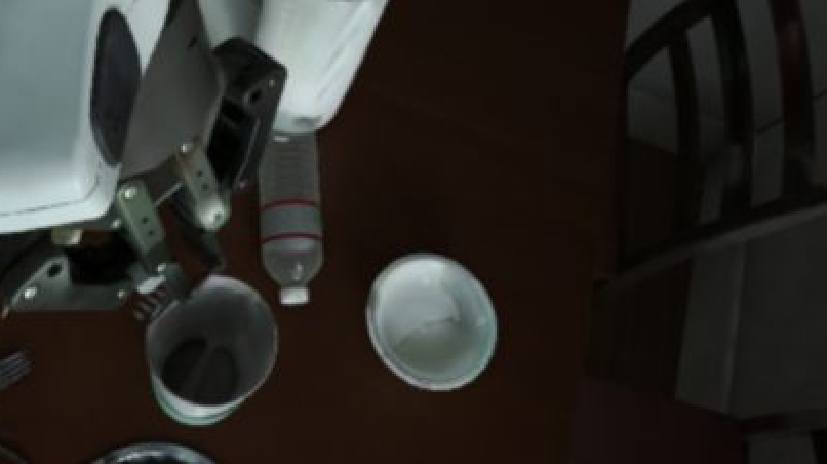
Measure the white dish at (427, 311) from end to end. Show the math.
Physical span ≈ 13.6 cm
Edge pixels: (400, 258), (463, 383)
Apparent span = sqrt((463 - 400)^2 + (383 - 258)^2) = 140 px
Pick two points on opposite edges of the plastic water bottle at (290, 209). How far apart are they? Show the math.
Physical span ≈ 18.0 cm
Edge pixels: (287, 117), (293, 287)
Apparent span = sqrt((293 - 287)^2 + (287 - 117)^2) = 170 px
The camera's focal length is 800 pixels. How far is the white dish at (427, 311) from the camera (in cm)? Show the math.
Distance = focal length * physical span / apparent span = 800 * 13.6 / 140 = 77.7 cm
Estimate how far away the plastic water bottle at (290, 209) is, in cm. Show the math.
Distance = focal length * physical span / apparent span = 800 * 18.0 / 170 = 84.7 cm
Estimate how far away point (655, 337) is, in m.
1.734
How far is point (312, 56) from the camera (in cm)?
76.3
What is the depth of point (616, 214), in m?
1.306
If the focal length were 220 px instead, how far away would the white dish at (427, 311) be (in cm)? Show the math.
Distance = focal length * physical span / apparent span = 220 * 13.6 / 140 = 21.4 cm
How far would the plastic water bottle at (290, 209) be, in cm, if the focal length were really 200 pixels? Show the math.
Distance = focal length * physical span / apparent span = 200 * 18.0 / 170 = 21.2 cm
